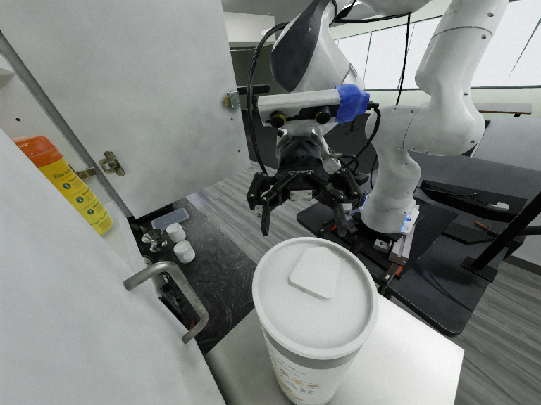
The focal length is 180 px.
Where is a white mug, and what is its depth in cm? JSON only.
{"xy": [175, 235], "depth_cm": 99.6}
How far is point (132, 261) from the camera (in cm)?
28.0
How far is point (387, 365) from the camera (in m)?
0.211
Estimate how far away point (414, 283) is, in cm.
54.6
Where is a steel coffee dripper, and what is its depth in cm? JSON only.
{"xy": [148, 237], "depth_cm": 99.9}
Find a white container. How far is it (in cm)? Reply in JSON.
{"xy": [326, 280], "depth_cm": 11.7}
